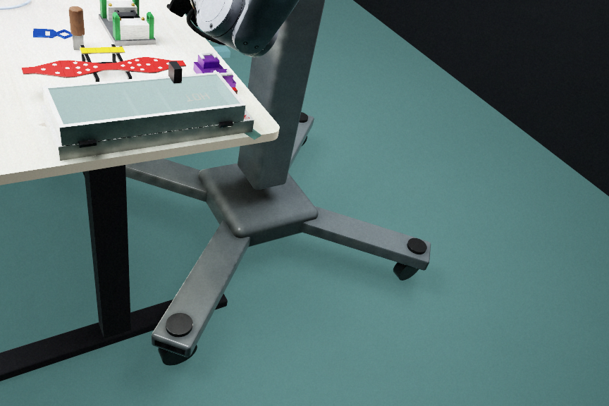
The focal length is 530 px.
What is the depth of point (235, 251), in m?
1.330
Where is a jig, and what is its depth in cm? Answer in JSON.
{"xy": [130, 21], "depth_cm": 108.5}
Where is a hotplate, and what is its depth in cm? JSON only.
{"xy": [149, 99], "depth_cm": 85.5}
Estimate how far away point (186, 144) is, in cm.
88.5
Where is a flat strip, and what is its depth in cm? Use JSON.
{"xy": [43, 70], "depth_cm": 87.4}
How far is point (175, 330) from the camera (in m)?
1.111
